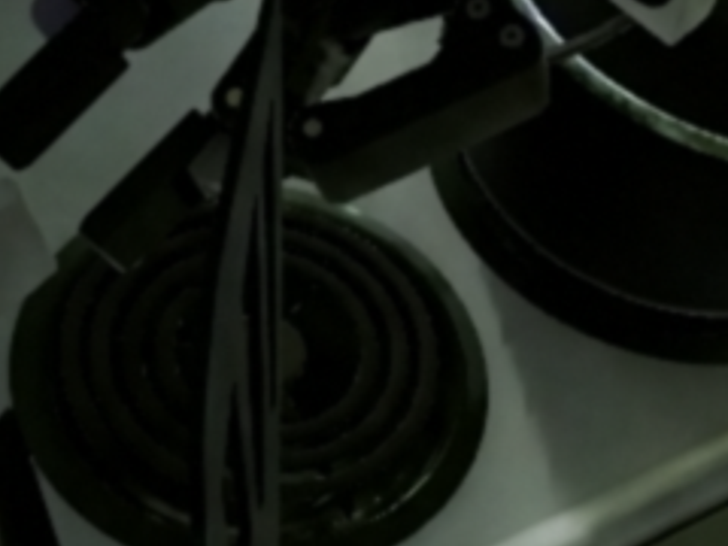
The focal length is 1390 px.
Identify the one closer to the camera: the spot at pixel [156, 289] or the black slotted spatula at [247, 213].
The black slotted spatula at [247, 213].
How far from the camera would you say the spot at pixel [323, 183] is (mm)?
311 millimetres.
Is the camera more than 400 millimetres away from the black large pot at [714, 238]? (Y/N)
Y.
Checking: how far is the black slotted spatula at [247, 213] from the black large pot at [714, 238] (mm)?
376 millimetres.
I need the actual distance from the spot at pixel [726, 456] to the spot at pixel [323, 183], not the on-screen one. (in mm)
326 millimetres.
